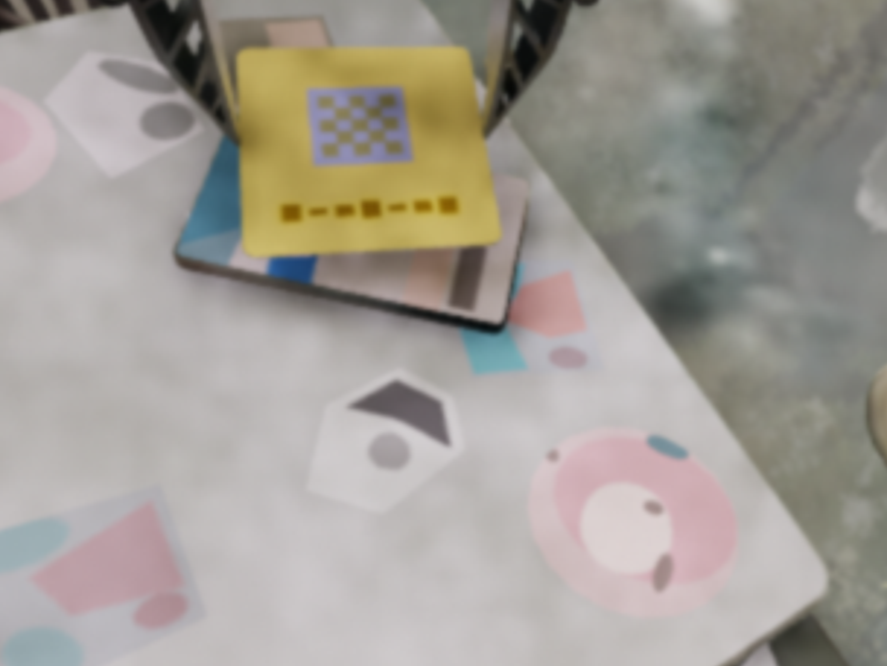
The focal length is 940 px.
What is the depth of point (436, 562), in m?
0.270
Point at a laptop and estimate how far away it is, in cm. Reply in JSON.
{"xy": [299, 641], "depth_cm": 25.3}
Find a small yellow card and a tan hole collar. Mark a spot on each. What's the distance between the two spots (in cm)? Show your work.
Small yellow card: at (339, 167), depth ≈ 29.7 cm
Tan hole collar: at (882, 398), depth ≈ 38.2 cm
Gap in the image plane ≈ 21.6 cm
Depth gap = 38.2 - 29.7 = 8.5 cm
Total distance = √(gap in the image plane² + depth gap²) = √(21.6² + 8.5²) = 23.2 cm
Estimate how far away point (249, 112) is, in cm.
30.2
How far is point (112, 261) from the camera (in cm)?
29.7
